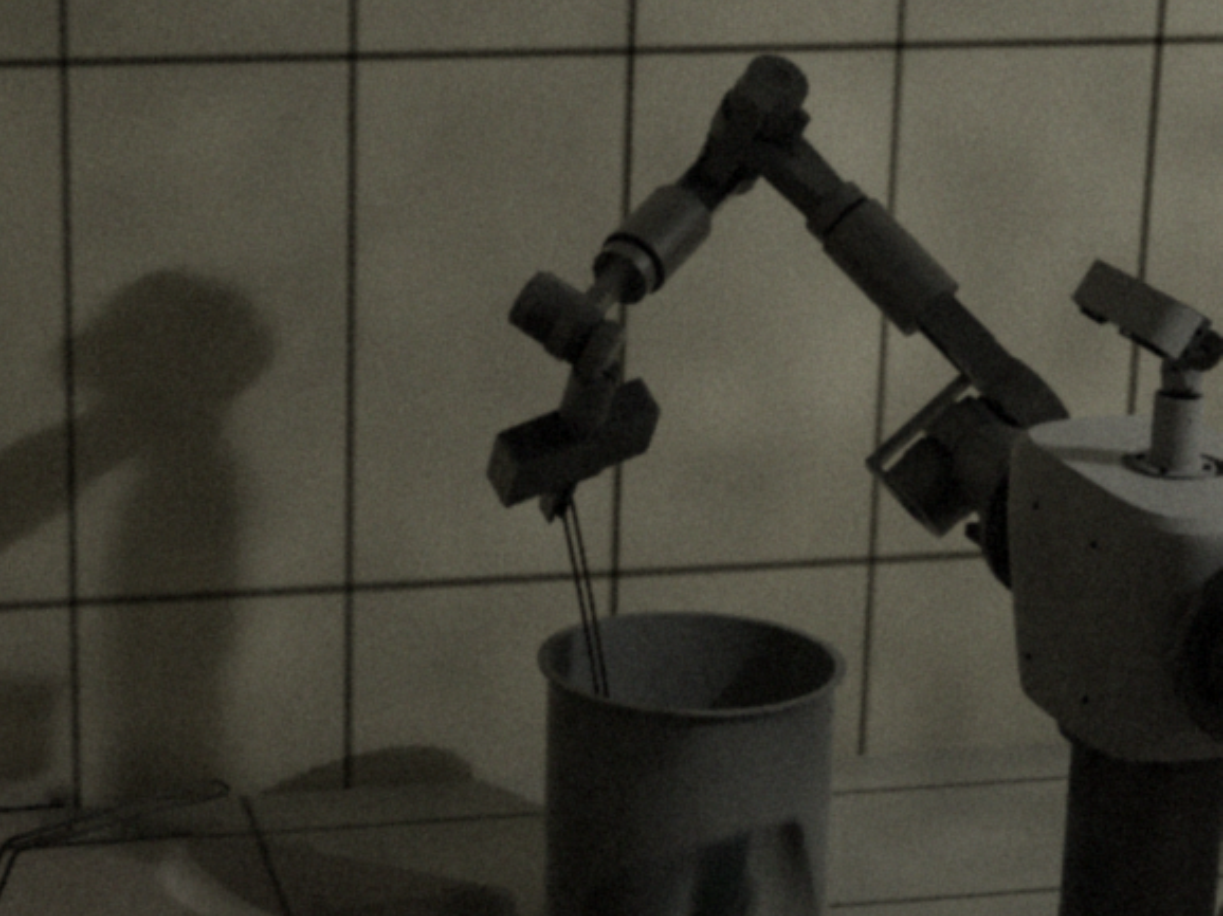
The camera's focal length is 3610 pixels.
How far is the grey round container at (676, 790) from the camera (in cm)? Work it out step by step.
True span ≈ 30.4 cm
Edges: (544, 790), (831, 790)
Span in the image = 831 - 544 = 287 px
Distance from the camera = focal length · true span / span in the image = 3610 · 30.4 / 287 = 382.4 cm
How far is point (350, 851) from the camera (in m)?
4.070
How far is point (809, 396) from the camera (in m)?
4.227
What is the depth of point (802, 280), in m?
4.181
